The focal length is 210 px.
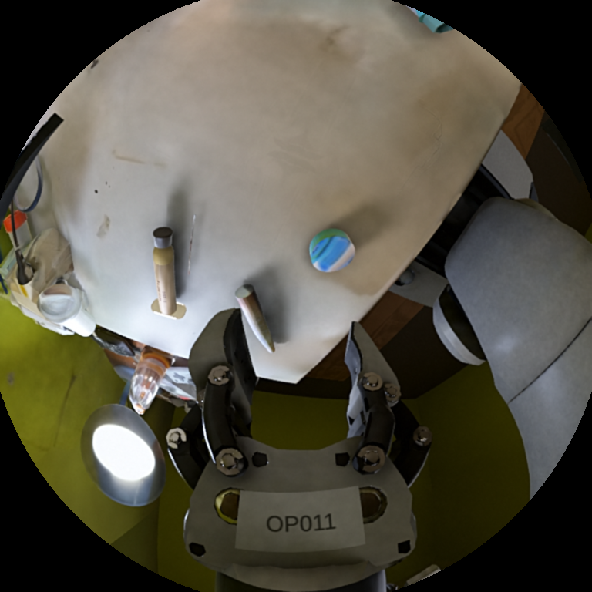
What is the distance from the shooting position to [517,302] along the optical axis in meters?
0.121

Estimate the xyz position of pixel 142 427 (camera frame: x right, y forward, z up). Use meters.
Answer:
(-0.296, 0.282, -0.253)

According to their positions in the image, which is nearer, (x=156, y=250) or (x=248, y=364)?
(x=248, y=364)

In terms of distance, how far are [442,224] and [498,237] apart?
1.338 ft

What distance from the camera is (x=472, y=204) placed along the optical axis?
410mm

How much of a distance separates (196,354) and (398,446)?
3.56 inches

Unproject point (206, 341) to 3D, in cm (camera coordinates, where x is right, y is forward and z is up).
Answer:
(-3.7, 8.1, -1.8)

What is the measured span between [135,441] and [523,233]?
0.621 m

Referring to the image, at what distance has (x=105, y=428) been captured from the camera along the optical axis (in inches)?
8.30

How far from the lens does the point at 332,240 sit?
0.142 meters

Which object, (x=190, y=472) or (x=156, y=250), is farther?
(x=156, y=250)

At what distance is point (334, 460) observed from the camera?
5.3 centimetres

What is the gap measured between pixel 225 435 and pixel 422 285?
619 mm

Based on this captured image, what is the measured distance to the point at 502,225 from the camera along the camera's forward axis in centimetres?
14.7

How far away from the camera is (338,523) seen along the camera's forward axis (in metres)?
0.035

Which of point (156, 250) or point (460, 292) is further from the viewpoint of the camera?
point (460, 292)

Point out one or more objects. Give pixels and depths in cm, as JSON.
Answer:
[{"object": "beige flux syringe", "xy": [163, 257], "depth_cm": 14.4}, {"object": "tapered tube", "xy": [259, 323], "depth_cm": 20.1}, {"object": "desk lamp", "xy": [105, 437], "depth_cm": 19.8}]

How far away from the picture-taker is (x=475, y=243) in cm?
18.3
